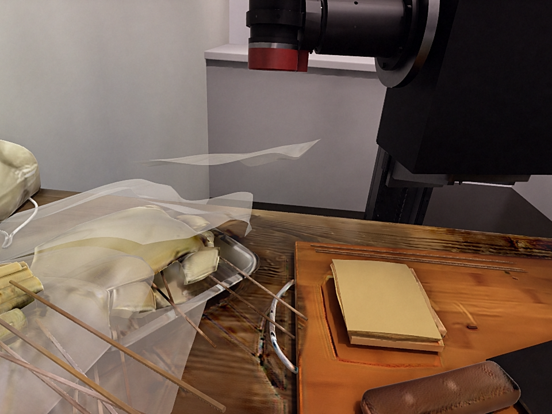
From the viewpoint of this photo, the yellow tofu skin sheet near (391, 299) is 33.1 centimetres away.
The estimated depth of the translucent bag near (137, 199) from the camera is 38.7 centimetres.
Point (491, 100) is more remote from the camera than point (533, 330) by 19.6 centimetres.
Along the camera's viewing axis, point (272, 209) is 205.5 centimetres out.
